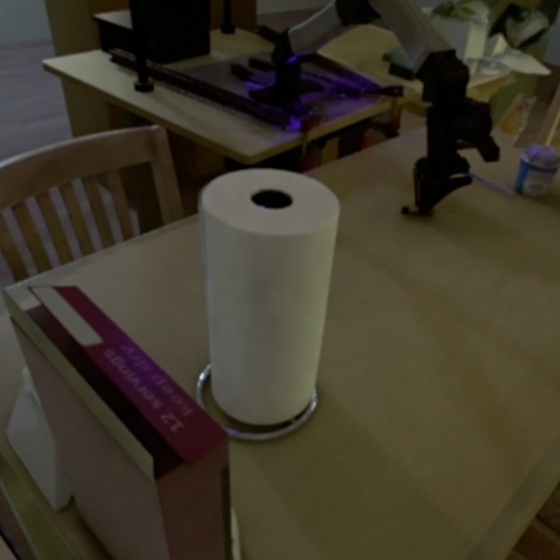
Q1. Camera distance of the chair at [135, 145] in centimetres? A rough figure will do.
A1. ~111 cm

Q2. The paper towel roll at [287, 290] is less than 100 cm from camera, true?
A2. Yes

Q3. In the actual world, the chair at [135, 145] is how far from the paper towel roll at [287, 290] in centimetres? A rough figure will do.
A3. ~69 cm

